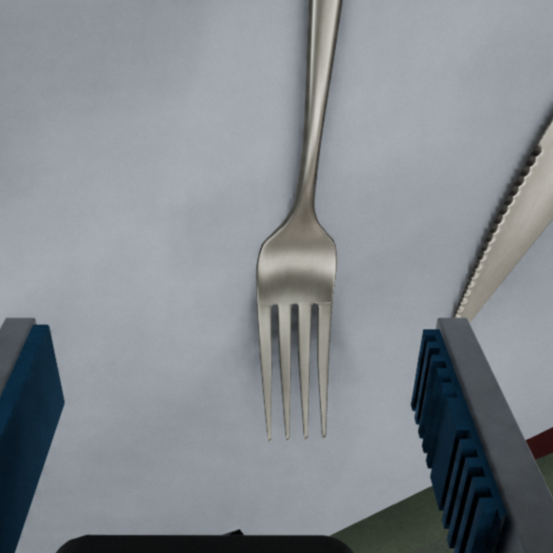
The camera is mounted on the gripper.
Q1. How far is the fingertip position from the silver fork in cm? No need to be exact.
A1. 7

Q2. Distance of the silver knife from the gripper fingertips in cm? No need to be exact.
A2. 11

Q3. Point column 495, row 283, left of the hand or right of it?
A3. right

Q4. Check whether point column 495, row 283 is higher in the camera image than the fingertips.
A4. yes

